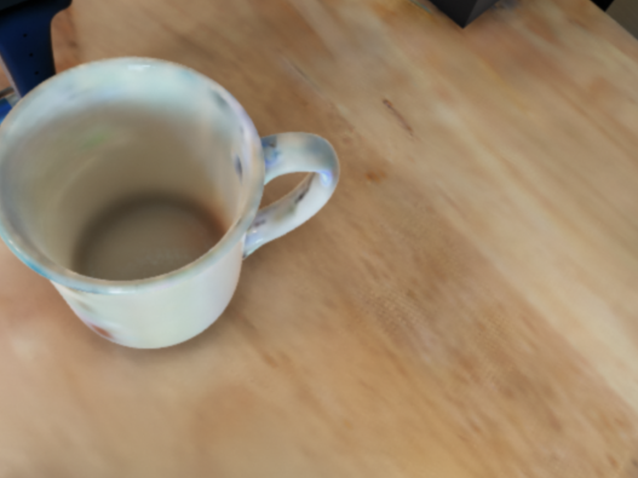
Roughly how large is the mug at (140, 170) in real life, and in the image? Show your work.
Actual size ≈ 8.6 cm
Edge pixels: (44, 79), (240, 264)
Apparent size = √((240 − 44)² + (264 − 79)²) = 270 px
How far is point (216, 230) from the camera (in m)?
0.283
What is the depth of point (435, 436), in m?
0.268
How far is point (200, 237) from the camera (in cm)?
28.3
